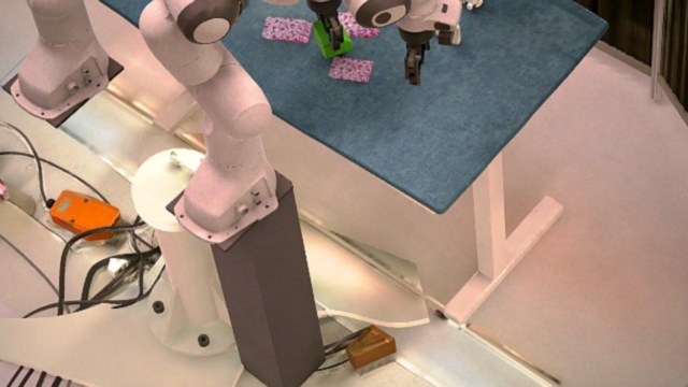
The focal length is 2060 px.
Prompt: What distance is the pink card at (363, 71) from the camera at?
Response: 4.36 meters

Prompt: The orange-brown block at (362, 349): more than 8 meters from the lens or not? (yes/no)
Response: No

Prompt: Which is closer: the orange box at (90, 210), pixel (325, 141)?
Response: Pixel (325, 141)

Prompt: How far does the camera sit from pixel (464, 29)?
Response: 4.41 meters

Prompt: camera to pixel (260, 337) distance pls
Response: 4.59 meters

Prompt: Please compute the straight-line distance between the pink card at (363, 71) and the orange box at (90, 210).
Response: 1.03 meters

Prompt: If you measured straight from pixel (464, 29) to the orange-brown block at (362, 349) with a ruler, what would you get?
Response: 0.83 meters

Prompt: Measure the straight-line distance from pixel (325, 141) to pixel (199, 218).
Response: 0.33 meters

